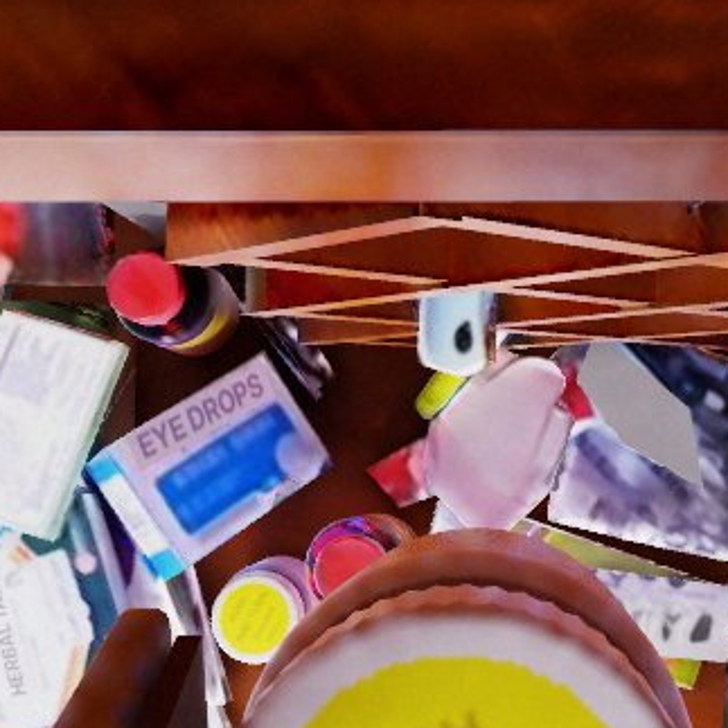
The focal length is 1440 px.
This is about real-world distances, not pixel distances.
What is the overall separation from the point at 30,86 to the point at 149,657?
59 mm

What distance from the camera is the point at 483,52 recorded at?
137 millimetres

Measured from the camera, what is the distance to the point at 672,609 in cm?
64.9

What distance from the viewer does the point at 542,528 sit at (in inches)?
25.97

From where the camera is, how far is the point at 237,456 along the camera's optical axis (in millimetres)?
650

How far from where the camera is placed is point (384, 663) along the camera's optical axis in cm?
10.7

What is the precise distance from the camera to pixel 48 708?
63.7cm

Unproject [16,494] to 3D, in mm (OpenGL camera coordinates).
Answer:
(-144, -54, -625)

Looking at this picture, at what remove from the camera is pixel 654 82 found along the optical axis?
13.5 centimetres

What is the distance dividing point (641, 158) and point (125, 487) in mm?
504

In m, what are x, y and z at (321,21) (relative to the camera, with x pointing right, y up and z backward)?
(-0.004, 0.033, -0.138)

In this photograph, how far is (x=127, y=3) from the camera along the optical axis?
14.1 centimetres

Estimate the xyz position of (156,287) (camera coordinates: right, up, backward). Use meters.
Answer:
(-0.085, 0.032, -0.609)

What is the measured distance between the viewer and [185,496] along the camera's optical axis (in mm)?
635
